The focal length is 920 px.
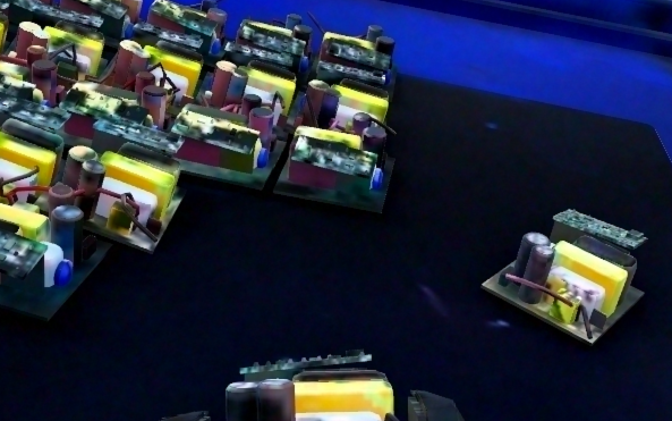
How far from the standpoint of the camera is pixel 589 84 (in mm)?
539

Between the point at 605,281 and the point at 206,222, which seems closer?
the point at 605,281

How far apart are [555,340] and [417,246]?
0.218ft

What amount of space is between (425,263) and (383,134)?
2.52 inches

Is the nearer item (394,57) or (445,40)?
(394,57)

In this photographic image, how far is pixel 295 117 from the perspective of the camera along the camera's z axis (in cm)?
41.3

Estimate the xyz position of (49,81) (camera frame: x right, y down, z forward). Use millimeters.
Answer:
(-121, -54, 393)

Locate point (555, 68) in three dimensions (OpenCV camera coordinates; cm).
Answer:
(13.1, -8.4, 55.5)

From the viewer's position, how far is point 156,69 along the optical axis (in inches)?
16.54

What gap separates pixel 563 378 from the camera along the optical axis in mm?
294

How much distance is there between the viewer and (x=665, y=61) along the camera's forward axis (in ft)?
1.96

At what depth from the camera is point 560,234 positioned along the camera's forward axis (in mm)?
342

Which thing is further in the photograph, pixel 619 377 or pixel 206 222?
pixel 206 222

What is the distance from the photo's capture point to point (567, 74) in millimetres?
549

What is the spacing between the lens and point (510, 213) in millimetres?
386

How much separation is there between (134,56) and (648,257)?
233mm

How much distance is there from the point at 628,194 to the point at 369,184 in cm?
12.9
